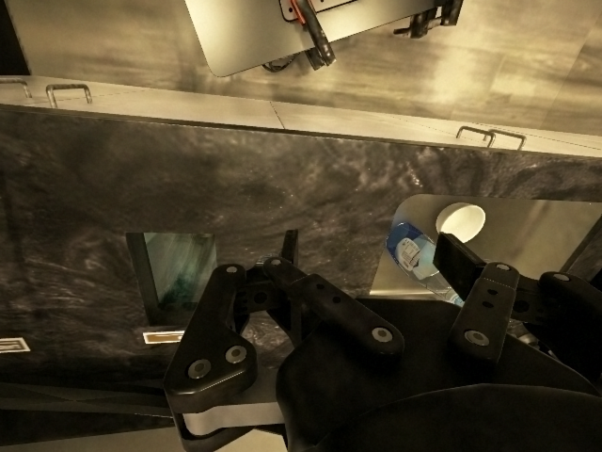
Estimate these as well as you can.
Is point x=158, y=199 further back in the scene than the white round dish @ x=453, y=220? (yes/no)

no

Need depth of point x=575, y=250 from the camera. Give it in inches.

25.2

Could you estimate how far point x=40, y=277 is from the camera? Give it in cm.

44.4

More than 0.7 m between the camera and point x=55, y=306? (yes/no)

no

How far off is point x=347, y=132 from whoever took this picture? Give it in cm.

52.2

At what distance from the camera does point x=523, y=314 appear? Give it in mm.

108

